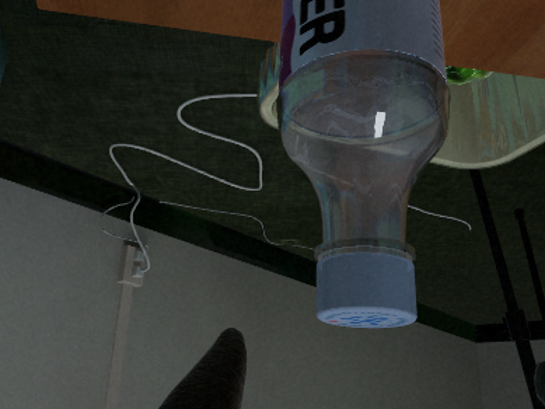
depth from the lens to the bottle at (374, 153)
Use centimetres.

~19.5cm

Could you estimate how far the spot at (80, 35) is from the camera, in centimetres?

~109.1cm

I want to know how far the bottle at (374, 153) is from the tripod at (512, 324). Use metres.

~0.993m

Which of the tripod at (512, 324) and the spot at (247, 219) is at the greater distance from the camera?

the spot at (247, 219)

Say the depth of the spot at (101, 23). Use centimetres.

~105.5cm

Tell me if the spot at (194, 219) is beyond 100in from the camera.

no

